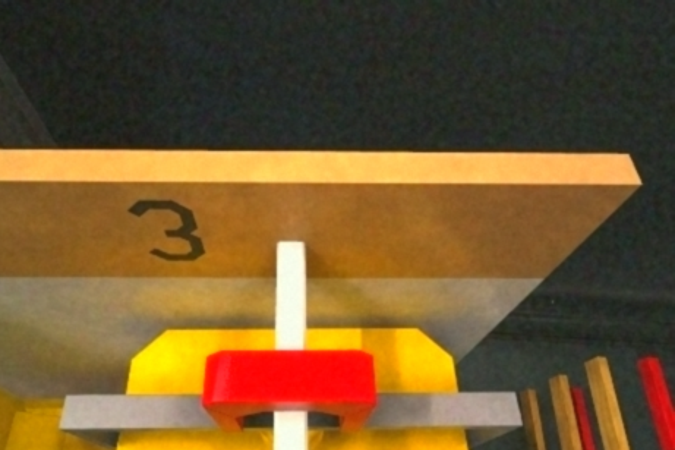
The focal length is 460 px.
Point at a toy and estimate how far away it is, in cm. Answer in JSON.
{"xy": [331, 393], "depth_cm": 10.2}
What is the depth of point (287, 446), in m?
0.106
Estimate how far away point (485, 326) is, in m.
0.190
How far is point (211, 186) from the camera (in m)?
0.111
